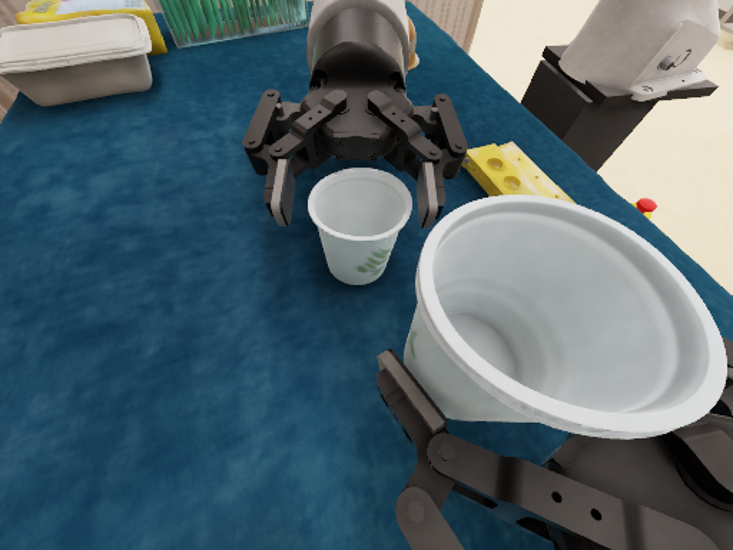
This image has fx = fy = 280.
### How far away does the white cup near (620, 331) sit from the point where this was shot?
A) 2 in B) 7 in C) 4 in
C

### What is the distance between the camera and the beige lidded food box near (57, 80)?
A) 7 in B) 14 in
B

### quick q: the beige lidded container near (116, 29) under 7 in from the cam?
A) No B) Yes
A

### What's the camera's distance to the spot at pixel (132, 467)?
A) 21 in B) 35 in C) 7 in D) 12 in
C

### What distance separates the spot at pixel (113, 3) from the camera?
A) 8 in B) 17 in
B

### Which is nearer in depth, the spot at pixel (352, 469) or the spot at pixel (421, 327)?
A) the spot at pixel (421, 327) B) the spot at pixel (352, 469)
A

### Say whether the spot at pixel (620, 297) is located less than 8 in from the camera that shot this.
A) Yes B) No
A

